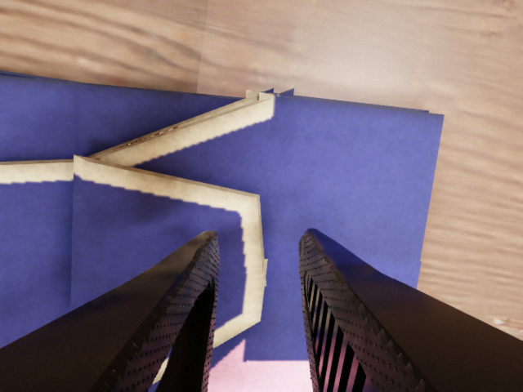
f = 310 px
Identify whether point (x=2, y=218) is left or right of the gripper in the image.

left

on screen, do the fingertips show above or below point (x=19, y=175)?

below

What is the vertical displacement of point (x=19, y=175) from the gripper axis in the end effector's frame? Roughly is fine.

up 1cm

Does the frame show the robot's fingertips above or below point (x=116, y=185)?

below

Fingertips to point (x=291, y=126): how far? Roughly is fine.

5cm

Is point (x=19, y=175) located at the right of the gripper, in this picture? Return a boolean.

false

